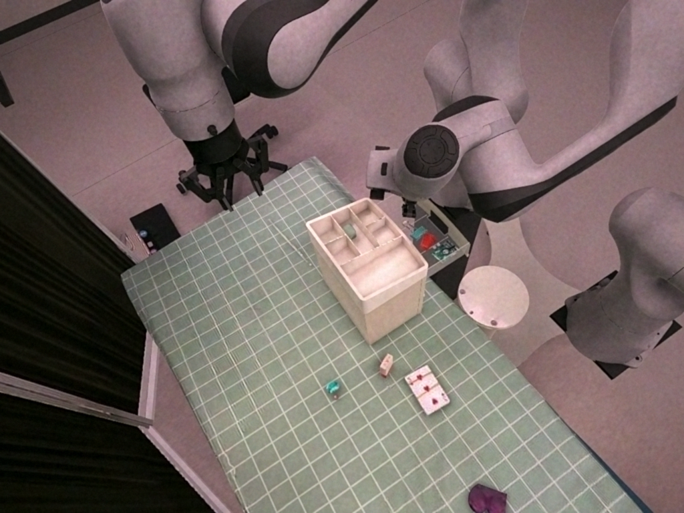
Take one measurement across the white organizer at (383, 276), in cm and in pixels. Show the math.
Physical size ≈ 30.8 cm
Opposite edges: (330, 290), (442, 212)
Size in the image = √((442 − 330)² + (290 − 212)²) = 136 px
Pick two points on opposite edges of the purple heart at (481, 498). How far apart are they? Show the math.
Physical size ≈ 6.8 cm
Opposite edges: (468, 498), (506, 498)
Size in the image = 506 − 468 = 38 px
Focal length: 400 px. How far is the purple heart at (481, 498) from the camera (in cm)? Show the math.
Depth = focal length × physical size ÷ size in the image = 400 × 6.8 ÷ 38 = 71.6 cm
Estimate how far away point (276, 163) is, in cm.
212.5
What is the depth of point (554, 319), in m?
0.909
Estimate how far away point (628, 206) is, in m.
0.617
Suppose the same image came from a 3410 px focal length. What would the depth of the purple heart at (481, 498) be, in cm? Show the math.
Depth = focal length × physical size ÷ size in the image = 3410 × 6.8 ÷ 38 = 610.2 cm
